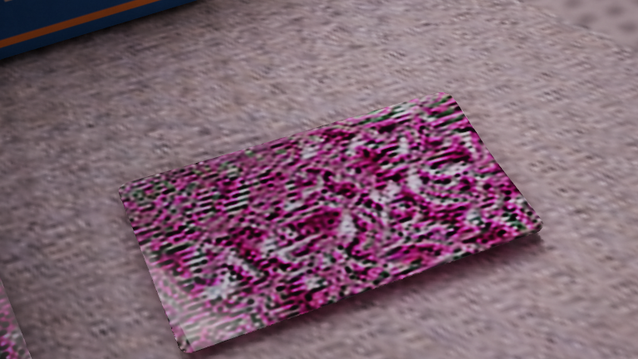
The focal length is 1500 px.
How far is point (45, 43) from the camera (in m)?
0.40
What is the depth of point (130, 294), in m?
0.34
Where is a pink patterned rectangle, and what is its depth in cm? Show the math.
Position in the image: (317, 234)
Endpoints: (149, 271), (490, 152)
Span in the image = sqrt((490 - 149)^2 + (271 - 152)^2) = 361 px
True span: about 8.7 cm
Depth = focal length * true span / span in the image = 1500 * 8.7 / 361 = 36.1 cm
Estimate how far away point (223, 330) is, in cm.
32.8
